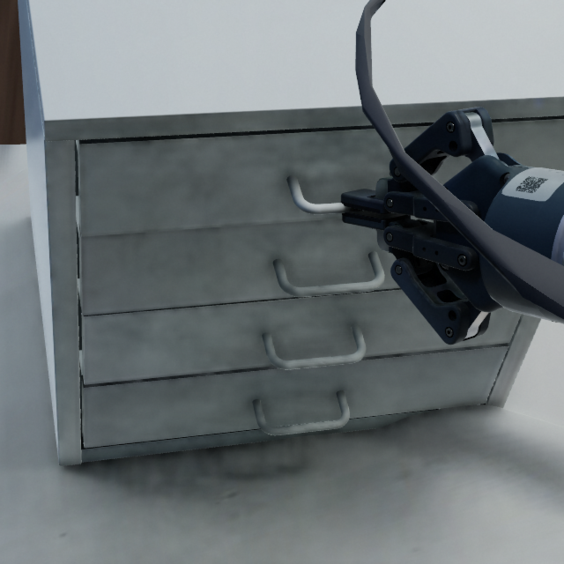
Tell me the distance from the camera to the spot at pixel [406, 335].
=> 898 mm.
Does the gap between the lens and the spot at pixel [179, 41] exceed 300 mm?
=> Yes.
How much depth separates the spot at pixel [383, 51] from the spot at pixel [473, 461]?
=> 231 mm.
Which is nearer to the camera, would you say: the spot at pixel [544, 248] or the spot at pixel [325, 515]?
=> The spot at pixel [544, 248].
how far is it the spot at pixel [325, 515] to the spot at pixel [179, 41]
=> 385 mm.
